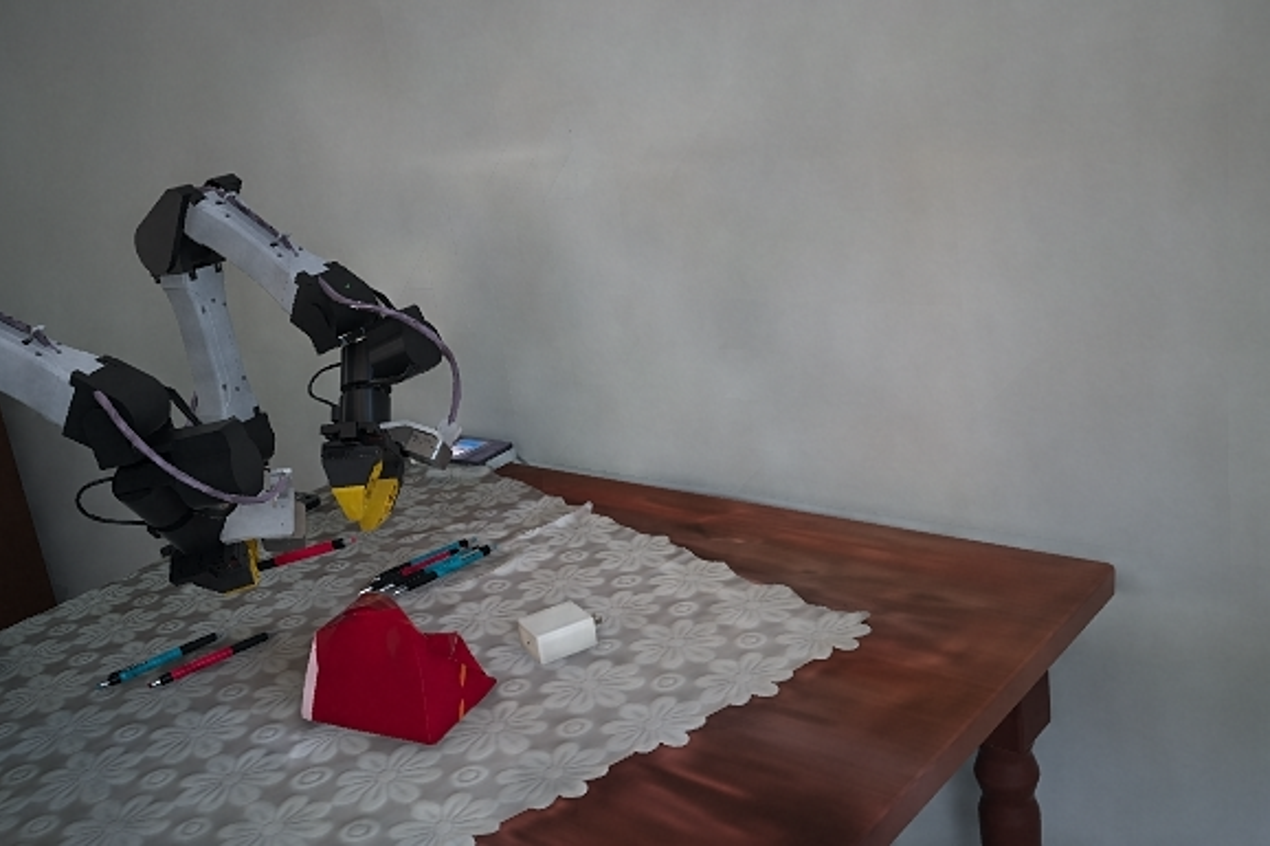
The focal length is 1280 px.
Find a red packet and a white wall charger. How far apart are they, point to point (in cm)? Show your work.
Red packet: at (392, 699), depth ≈ 109.8 cm
White wall charger: at (550, 633), depth ≈ 117.2 cm
Gap across the image ≈ 14.2 cm
Depth gap = 117.2 − 109.8 = 7.4 cm
Total distance = √(gap across the image² + depth gap²) = √(14.2² + 7.4²) = 16.0 cm
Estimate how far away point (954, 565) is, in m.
1.242
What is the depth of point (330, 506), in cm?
168.1
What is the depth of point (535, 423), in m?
1.709
